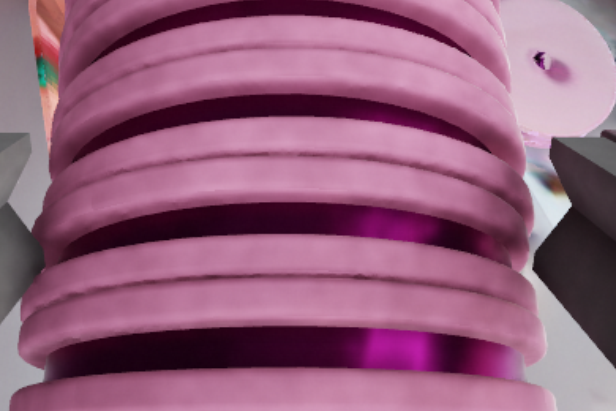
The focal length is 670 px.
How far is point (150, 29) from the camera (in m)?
0.103
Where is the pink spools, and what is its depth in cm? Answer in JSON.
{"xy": [300, 185], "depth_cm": 8.3}
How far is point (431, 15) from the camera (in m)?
0.102
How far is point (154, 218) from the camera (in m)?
0.090
